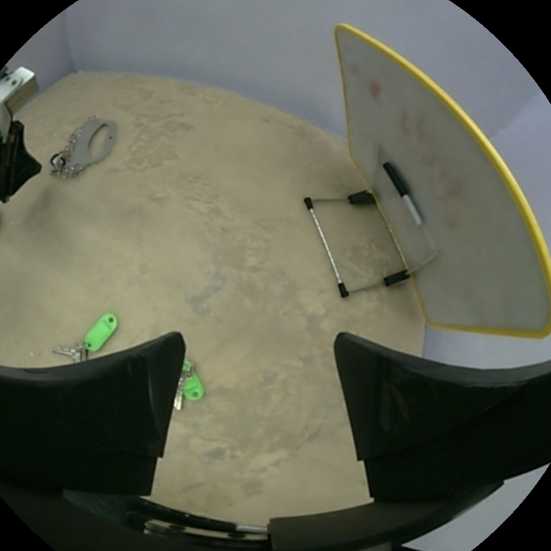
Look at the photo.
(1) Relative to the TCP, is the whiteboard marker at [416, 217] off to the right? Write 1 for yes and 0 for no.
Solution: 1
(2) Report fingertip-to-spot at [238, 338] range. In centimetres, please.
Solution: 15.3
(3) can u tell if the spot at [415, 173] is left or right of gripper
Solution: right
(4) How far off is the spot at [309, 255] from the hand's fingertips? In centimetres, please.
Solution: 22.2
